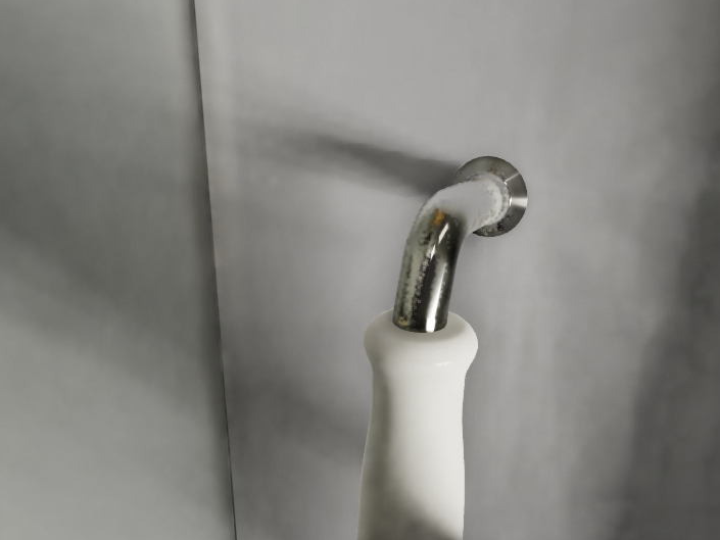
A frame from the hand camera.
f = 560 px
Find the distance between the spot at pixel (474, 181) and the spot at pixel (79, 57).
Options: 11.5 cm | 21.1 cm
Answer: 11.5 cm
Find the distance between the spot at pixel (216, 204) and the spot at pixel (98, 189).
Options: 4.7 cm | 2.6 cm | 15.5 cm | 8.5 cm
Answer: 4.7 cm
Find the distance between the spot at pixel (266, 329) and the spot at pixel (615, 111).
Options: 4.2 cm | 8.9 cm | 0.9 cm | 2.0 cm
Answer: 8.9 cm
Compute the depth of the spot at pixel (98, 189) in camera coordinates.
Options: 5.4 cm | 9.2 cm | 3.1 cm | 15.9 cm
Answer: 15.9 cm
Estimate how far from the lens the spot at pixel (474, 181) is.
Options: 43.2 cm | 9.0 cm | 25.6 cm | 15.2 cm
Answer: 9.0 cm
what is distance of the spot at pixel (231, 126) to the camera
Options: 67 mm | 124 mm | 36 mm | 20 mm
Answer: 124 mm
